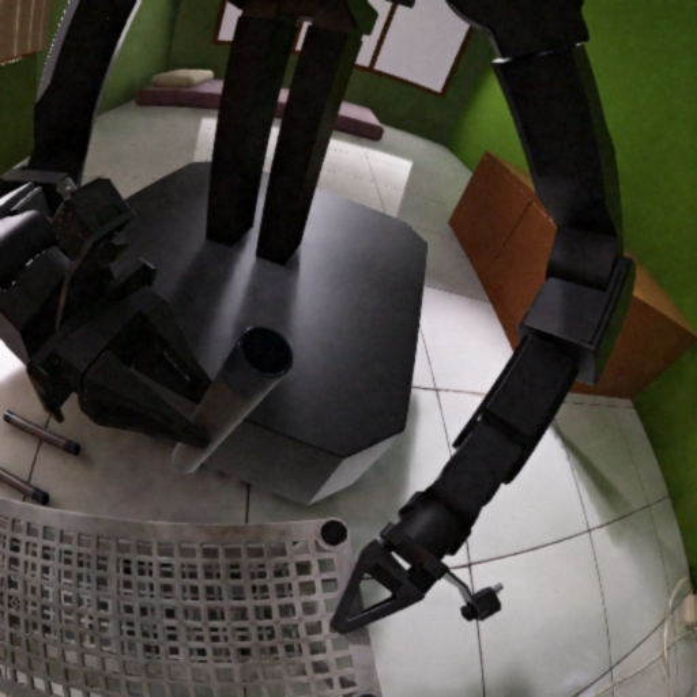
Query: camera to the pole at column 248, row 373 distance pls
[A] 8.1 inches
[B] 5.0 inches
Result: B
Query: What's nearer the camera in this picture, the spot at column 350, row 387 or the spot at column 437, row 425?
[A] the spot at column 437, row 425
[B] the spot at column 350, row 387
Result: B
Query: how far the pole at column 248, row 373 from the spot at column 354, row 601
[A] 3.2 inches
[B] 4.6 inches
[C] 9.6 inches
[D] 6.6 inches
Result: C
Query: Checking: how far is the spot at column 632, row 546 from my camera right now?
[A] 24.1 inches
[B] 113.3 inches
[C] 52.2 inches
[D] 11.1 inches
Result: A
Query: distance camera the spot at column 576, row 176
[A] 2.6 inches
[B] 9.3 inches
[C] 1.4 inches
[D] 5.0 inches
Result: B
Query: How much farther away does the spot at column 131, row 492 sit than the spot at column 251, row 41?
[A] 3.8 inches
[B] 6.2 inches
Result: B
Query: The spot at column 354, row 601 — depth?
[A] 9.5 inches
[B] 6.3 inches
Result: A
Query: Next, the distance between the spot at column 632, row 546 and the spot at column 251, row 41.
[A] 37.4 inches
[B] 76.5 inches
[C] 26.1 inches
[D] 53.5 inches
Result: D
